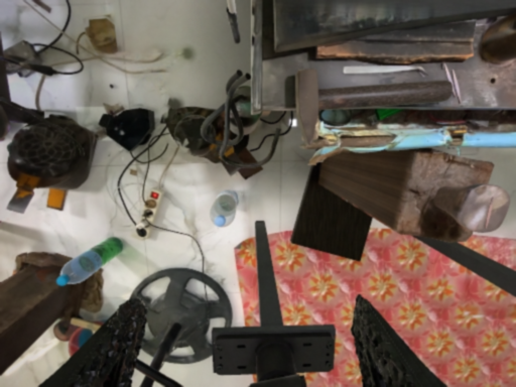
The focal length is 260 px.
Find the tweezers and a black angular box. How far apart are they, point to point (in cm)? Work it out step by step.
Tweezers: at (355, 70), depth ~ 37.5 cm
Black angular box: at (126, 125), depth ~ 98.1 cm
Gap across the image ~ 64.2 cm
Depth gap = 98.1 - 37.5 = 60.6 cm
Straight-line distance = sqrt(gap across the image**2 + depth gap**2) = sqrt(64.2**2 + 60.6**2) = 88.3 cm
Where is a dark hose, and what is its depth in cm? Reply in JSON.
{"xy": [245, 78], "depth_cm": 42.0}
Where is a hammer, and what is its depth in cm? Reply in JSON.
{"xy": [431, 91], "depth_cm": 36.1}
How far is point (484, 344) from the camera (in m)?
1.268
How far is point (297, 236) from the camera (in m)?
1.095
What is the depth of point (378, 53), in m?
0.357
